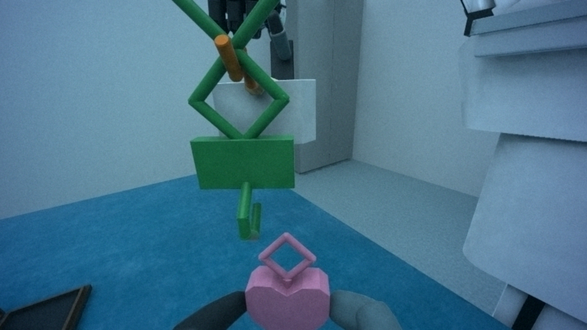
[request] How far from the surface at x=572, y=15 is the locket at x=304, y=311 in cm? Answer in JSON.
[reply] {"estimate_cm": 25.7}
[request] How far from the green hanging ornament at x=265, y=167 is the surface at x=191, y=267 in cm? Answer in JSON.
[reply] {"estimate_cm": 32.0}
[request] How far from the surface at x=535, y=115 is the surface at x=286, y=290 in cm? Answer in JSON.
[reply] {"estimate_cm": 24.8}
